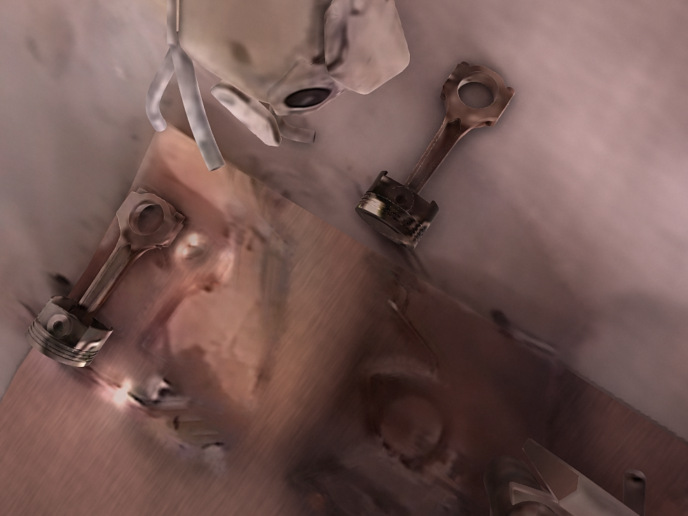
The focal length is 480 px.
camera-nearest of the piston at (x=402, y=212) and the engine component at (x=296, y=47)	The engine component
the spot at pixel (x=274, y=129) compared to the spot at pixel (x=248, y=92), nearer	The spot at pixel (x=248, y=92)
the spot at pixel (x=449, y=78) distance from viewpoint	19.1 in
measured depth of the spot at pixel (x=406, y=50)	17.2 in
the piston at (x=402, y=212) to the engine component at (x=296, y=47) dist	6.6 in
distance from camera to the spot at pixel (x=231, y=103)	17.8 in
which nearer the spot at pixel (x=234, y=48) vs the spot at pixel (x=509, y=499)	The spot at pixel (x=509, y=499)
